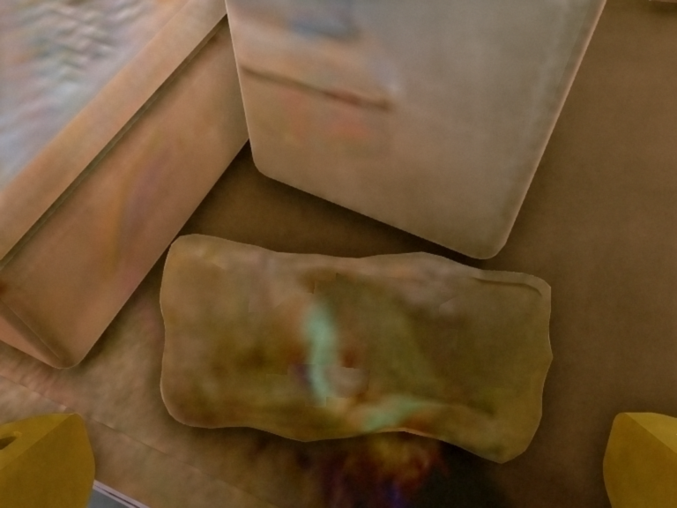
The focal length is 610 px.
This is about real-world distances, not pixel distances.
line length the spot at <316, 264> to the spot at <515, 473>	2 inches
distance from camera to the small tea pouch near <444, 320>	4 inches
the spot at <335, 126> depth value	4 inches
